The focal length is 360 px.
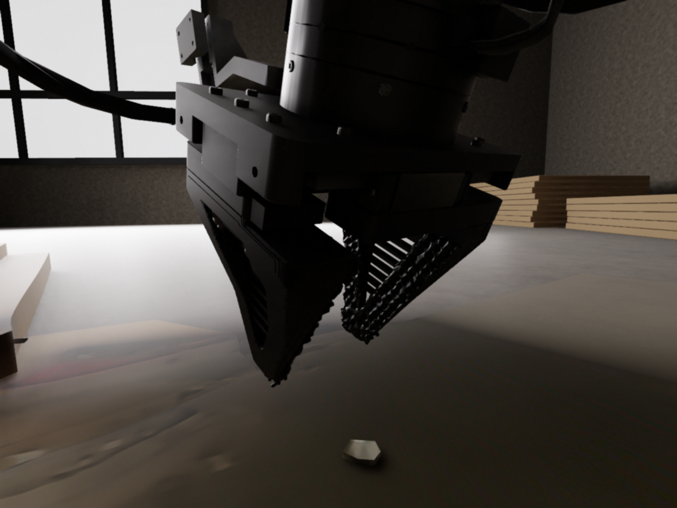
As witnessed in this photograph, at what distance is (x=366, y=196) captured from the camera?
91 mm

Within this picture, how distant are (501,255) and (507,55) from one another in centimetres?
103.2

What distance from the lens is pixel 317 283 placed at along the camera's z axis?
8.8 centimetres

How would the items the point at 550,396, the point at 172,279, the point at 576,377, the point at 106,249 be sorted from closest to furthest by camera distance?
the point at 550,396, the point at 576,377, the point at 172,279, the point at 106,249

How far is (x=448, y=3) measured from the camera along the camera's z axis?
7.9 centimetres

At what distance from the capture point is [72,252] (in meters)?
1.267

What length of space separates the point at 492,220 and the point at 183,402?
0.230 metres

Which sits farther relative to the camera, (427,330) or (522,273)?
(522,273)

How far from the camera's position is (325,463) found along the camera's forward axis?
6.96 inches

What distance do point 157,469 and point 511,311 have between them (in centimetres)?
39.1

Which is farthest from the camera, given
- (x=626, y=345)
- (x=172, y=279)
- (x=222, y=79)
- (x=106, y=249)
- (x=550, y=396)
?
(x=106, y=249)

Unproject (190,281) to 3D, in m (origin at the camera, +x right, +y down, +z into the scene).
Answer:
(-0.293, 0.055, 0.708)

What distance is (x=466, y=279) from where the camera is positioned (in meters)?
0.697

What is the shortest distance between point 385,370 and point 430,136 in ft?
0.702

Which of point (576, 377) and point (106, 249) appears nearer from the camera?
point (576, 377)

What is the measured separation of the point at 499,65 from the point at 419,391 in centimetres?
20.7

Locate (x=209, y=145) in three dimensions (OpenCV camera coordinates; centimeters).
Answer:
(-3.4, -2.9, 9.5)

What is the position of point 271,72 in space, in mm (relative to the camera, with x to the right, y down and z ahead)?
(-22, -58, 114)

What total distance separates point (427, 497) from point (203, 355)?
0.764 ft

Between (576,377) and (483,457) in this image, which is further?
(576,377)

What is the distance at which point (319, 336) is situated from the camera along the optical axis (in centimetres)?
37.1

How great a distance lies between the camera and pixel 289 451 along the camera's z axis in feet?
0.610

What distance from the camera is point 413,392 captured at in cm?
24.0
